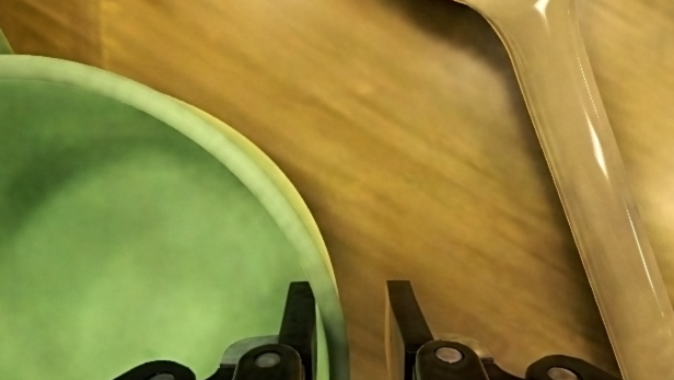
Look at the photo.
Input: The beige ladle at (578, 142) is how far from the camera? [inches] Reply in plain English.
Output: The beige ladle at (578, 142) sits 4.7 inches from the camera.
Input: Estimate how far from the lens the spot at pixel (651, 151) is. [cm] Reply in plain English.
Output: The spot at pixel (651, 151) lies at roughly 13.9 centimetres from the camera.
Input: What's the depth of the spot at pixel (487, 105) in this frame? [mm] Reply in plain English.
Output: The camera sees the spot at pixel (487, 105) at a depth of 141 millimetres.
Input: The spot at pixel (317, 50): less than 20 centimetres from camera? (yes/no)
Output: Yes.
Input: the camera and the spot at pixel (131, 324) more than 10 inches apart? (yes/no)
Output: No.
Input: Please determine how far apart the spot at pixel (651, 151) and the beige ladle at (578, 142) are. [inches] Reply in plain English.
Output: As the crow flies, the spot at pixel (651, 151) to the beige ladle at (578, 142) is 1.6 inches.
